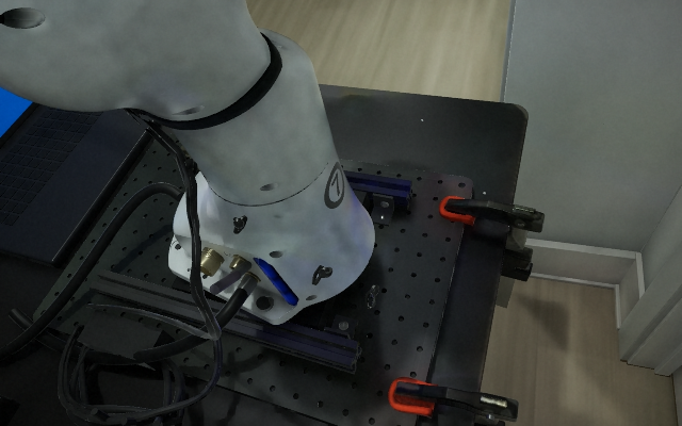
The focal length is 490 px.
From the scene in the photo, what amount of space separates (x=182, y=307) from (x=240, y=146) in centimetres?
26.6

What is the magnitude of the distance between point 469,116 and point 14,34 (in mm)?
558

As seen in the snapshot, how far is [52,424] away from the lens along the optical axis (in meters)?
0.506

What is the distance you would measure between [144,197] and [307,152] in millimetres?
286

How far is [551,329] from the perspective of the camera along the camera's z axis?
127.3 centimetres

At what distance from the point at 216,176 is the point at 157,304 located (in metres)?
0.238

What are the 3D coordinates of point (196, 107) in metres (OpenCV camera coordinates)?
(-0.081, -0.059, 0.271)

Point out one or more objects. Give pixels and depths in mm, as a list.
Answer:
- black clamp (512, 267): 588 mm

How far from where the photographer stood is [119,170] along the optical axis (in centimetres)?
68.5

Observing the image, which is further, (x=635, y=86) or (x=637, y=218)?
(x=637, y=218)

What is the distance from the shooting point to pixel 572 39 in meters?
0.793

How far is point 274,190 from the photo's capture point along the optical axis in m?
0.358

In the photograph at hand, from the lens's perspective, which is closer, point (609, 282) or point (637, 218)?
point (637, 218)

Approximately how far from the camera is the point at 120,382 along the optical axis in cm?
51.9

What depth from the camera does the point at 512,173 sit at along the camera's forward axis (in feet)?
1.914

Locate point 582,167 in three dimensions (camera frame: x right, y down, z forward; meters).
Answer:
(0.504, -0.094, 1.015)

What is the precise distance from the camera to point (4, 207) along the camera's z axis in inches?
26.74

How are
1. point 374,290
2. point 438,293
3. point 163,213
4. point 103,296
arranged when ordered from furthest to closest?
point 163,213 → point 103,296 → point 438,293 → point 374,290
